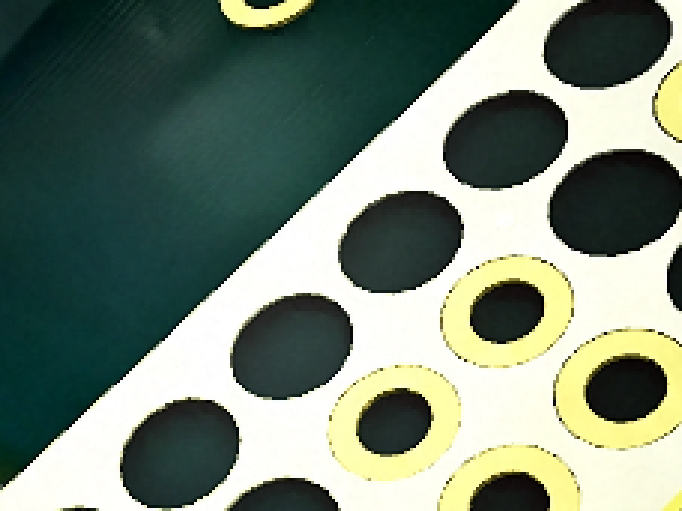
Let me know the depth of the point at x=447, y=401. Measure in m.
About 0.324 metres
I want to know how far the point at x=495, y=16 is from the camera. Measure in m.
About 0.382 metres
From this vantage point, how far off is the point at x=204, y=34 in m?
About 0.406 metres
Could you estimate how far the point at x=225, y=321 is from the camera in m?
About 0.350 metres
For this image, determine the depth of the point at x=504, y=216. Measure in m.
About 0.345 metres
does the point at x=384, y=64 sit further than 0.2 metres away from the lens
(Y/N)
Y
Please report the distance between the lens and the point at x=258, y=150. Measure in m.
About 0.380 metres
Could you work out the distance between the point at x=258, y=150 and the point at x=495, y=16 in m?
About 0.055 metres
